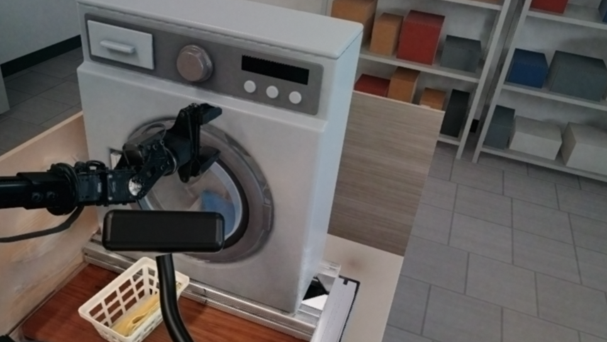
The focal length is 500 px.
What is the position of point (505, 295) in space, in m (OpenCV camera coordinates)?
(0.883, 0.545, 2.212)

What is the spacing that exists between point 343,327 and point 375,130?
0.396m

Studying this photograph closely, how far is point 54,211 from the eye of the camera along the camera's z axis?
0.463 m

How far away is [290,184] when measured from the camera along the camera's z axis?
698 mm

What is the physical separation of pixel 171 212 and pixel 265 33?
0.358 meters

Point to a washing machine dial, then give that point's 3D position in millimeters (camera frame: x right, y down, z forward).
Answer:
(190, 57), at (-144, -146, 646)

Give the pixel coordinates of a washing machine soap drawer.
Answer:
(130, 39)

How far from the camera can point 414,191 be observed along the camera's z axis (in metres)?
1.071

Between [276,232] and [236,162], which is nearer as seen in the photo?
[236,162]

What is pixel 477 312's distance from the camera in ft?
6.918

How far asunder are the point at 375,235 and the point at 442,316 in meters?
1.092

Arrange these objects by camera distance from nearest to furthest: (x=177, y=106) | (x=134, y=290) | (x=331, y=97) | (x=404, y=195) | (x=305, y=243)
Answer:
(x=331, y=97)
(x=177, y=106)
(x=305, y=243)
(x=134, y=290)
(x=404, y=195)

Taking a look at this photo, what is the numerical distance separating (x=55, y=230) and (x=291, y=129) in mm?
303

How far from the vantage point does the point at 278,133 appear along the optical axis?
66.4 cm

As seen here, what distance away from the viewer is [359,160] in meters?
1.078

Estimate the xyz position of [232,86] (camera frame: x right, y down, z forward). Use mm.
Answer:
(-94, -112, 669)

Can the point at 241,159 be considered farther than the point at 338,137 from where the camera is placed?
No

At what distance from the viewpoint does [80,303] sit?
843 millimetres

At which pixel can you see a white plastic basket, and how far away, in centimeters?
(122, 278), 82.6 centimeters

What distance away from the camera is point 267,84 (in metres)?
0.651
